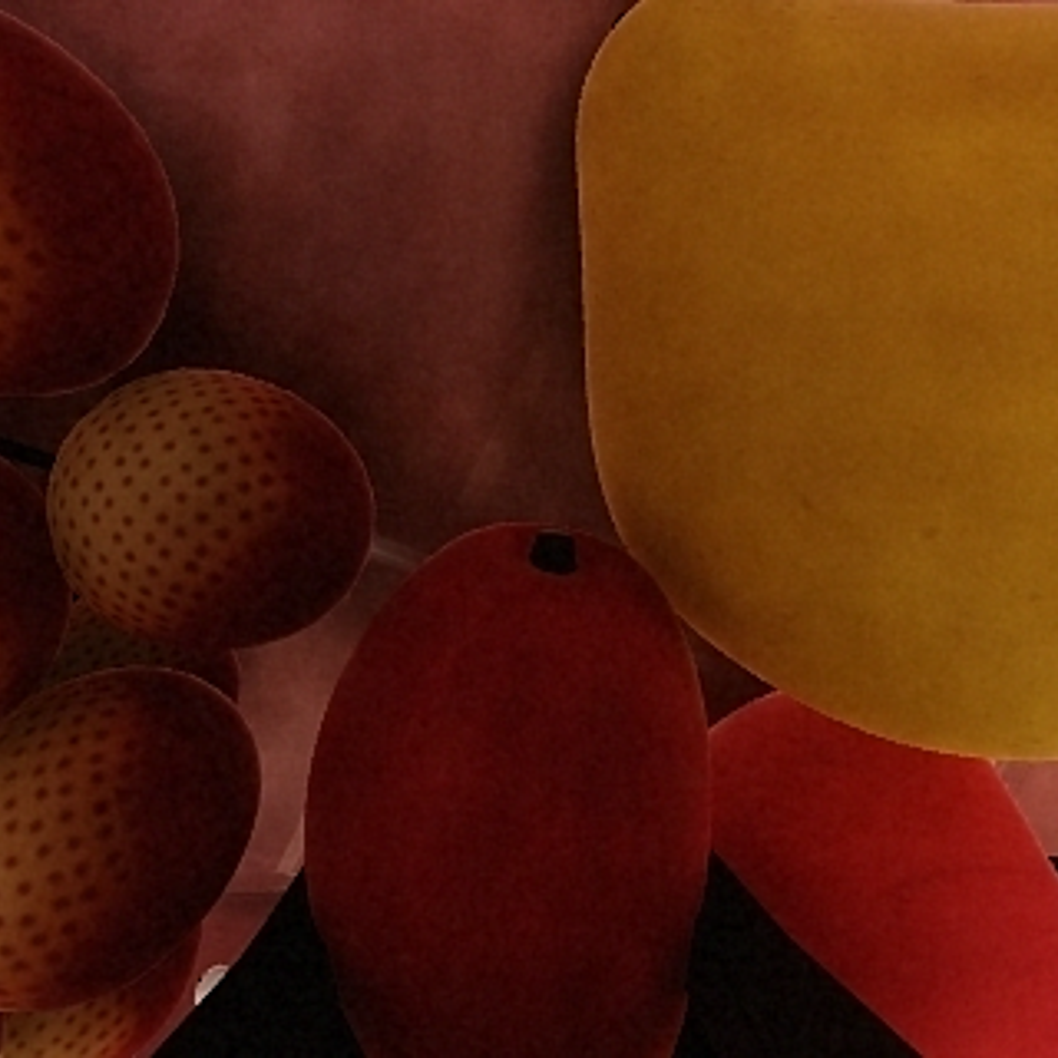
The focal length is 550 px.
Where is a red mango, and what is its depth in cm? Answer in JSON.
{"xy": [563, 686], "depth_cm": 4.6}
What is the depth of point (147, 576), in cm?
5.5
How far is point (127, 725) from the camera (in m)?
0.06
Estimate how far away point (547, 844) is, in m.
0.05
